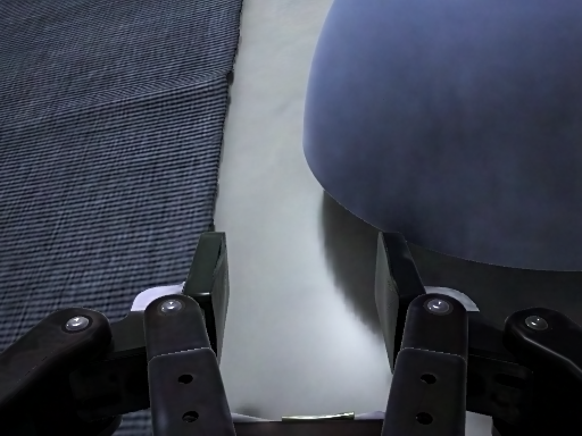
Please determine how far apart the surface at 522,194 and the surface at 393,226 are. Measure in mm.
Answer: 37
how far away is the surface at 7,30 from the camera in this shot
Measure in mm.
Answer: 415
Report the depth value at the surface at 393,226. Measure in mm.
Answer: 171
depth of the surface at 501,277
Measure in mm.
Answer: 193
